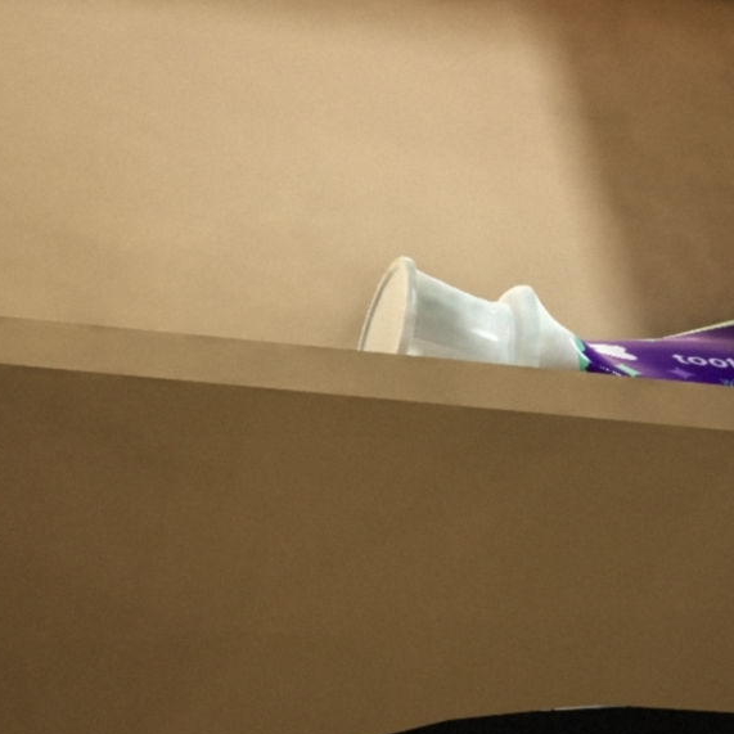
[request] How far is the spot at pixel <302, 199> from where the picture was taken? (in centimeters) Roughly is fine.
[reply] 53 cm
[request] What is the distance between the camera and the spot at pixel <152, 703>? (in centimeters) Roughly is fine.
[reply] 41 cm
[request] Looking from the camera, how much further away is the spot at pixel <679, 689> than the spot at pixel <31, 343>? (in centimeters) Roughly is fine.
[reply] 6 cm
